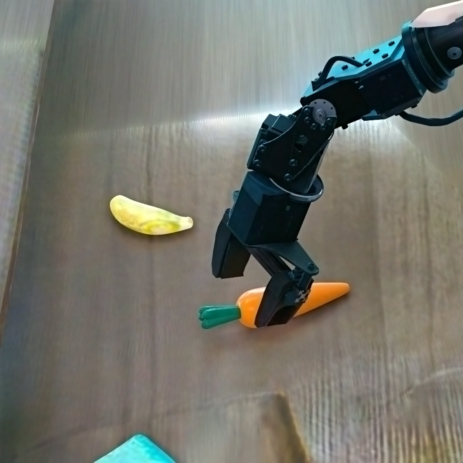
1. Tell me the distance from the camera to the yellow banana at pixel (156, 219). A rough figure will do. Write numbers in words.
one hundred sixteen centimetres
